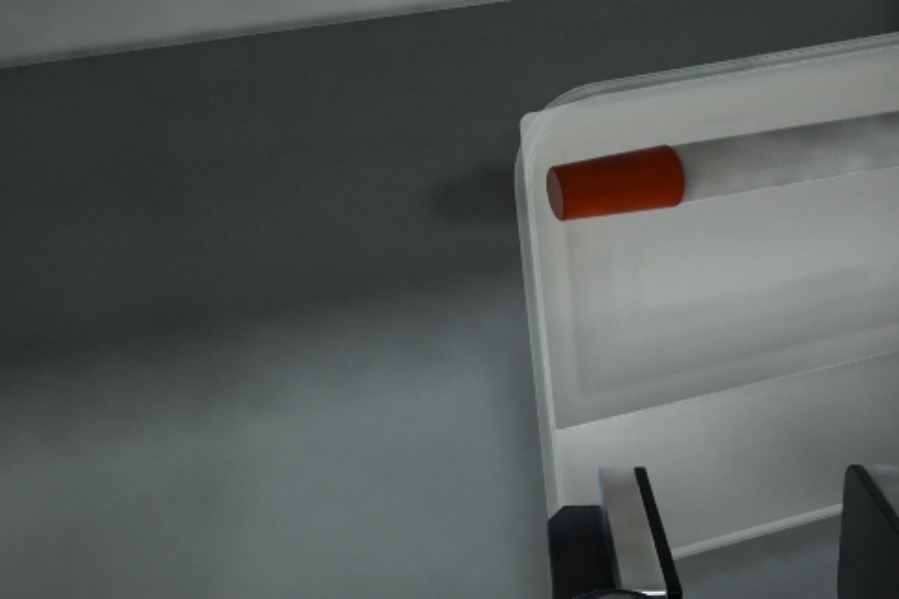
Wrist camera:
Query: Lateral offset, tool tip to point <797, 557>? Round it.
Result: 2 inches right or so.
Query: Lateral offset, tool tip to point <448, 538>? Round it.
Result: 2 inches left or so.
Query: Lateral offset, tool tip to point <372, 390>? Round it.
Result: 3 inches left or so.
Query: Where is the red-capped clear cylinder relative to my fingertips, in my own frame? Round it.
Result: Go 1 inch right, 1 inch up and 6 inches forward.
Query: How deep is point <448, 538> relative to the fingertips, in the gripper's pointing direction? Round it.
Result: Looks like 6 inches.
Query: how about point <448, 538>, up or down from the gripper axis in the gripper cam?
Result: Down, in its own frame.
Query: What distance separates point <372, 390> from the camera? Round it.
Result: Somewhere near 12 inches.
